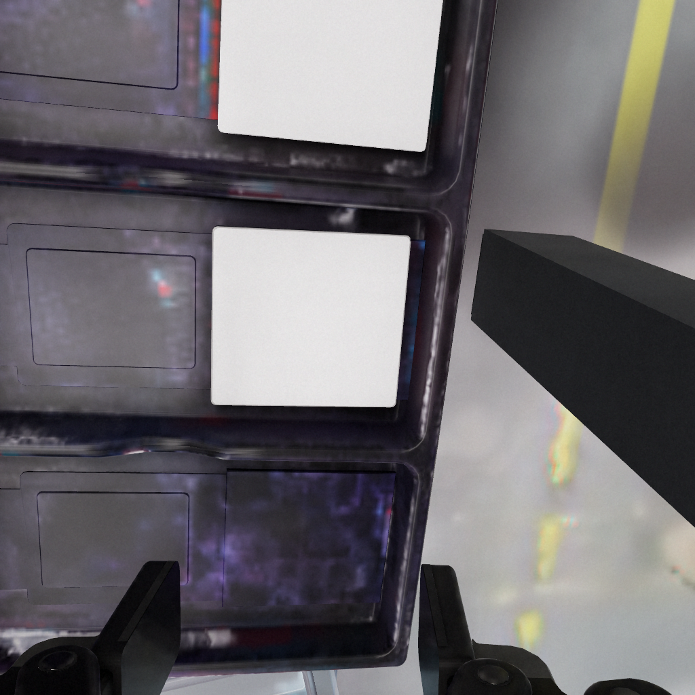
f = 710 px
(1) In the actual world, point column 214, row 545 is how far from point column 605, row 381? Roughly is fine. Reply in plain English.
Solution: It's about 0.51 m.
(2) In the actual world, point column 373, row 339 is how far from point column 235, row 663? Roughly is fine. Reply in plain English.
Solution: It's about 0.10 m.
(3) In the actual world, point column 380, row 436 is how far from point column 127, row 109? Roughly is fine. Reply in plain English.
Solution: It's about 0.10 m.
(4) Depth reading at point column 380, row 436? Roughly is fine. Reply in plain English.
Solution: Roughly 0.18 m.
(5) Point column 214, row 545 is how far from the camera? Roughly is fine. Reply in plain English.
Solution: The depth is 0.20 m.
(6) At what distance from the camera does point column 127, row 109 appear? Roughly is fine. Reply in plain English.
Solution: The depth is 0.16 m.
